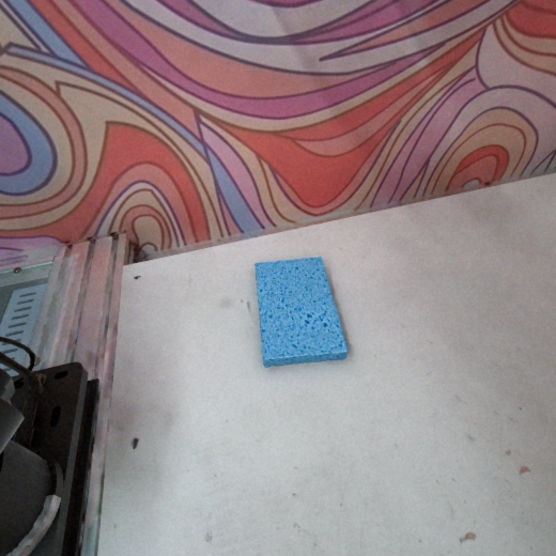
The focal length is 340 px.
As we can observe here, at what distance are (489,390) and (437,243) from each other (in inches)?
7.00

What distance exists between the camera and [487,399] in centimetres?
28.4

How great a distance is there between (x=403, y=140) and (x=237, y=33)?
257mm

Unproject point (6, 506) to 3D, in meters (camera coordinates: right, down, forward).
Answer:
(-0.146, 0.122, 0.185)

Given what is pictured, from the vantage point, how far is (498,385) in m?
0.292

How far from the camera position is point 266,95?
37.9cm

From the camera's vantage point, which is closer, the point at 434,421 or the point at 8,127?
the point at 434,421

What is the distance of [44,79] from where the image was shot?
31.0 cm

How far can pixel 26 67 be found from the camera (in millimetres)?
300

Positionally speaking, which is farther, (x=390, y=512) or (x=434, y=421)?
(x=434, y=421)

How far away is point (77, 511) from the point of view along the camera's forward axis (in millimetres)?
244

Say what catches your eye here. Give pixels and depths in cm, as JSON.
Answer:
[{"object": "blue cleaning sponge", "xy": [297, 298], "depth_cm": 34.2}]

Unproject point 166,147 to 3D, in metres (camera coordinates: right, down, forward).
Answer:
(-0.130, -0.153, 0.387)

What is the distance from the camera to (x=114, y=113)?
348mm

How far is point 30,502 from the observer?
201 millimetres

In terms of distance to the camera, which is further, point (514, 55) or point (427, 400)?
point (514, 55)

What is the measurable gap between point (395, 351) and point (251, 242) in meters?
0.207

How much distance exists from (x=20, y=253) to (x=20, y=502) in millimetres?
346
